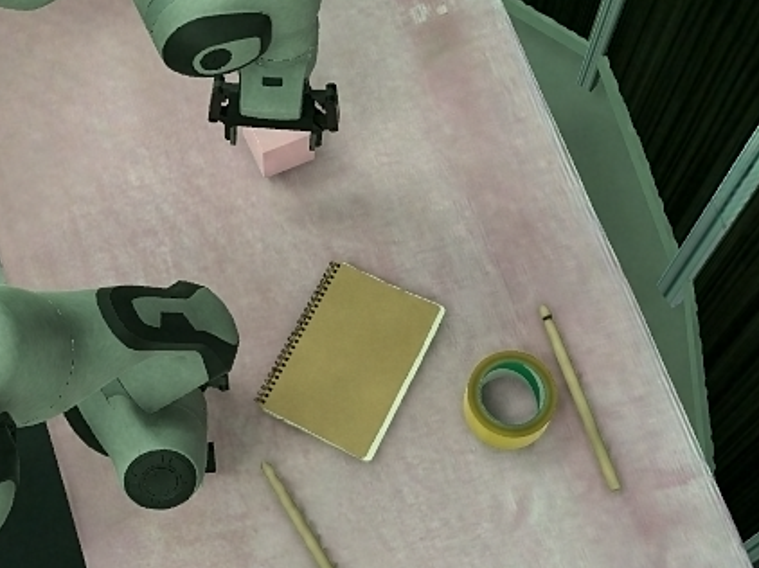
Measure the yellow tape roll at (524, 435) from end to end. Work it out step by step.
Real size ≈ 11.3 cm
Opposite edges: (487, 443), (531, 355)
Apparent size = √((531 − 487)² + (443 − 355)²) = 98 px
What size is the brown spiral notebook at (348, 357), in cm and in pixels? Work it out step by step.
Real size ≈ 20.9 cm
Opposite edges: (310, 434), (386, 283)
Apparent size = √((386 − 310)² + (434 − 283)²) = 169 px
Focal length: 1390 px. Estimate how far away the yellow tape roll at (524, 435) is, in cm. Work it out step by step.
Distance = focal length × real size / apparent size = 1390 × 11.3 / 98 = 160.3 cm
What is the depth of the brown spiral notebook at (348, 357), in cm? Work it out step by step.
Distance = focal length × real size / apparent size = 1390 × 20.9 / 169 = 171.9 cm
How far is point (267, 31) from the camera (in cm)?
135.8
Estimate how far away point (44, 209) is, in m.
1.721
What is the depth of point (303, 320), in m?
1.658
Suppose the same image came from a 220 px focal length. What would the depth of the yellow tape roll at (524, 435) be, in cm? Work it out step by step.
Distance = focal length × real size / apparent size = 220 × 11.3 / 98 = 25.4 cm
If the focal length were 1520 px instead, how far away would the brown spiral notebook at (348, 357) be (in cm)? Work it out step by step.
Distance = focal length × real size / apparent size = 1520 × 20.9 / 169 = 188.0 cm
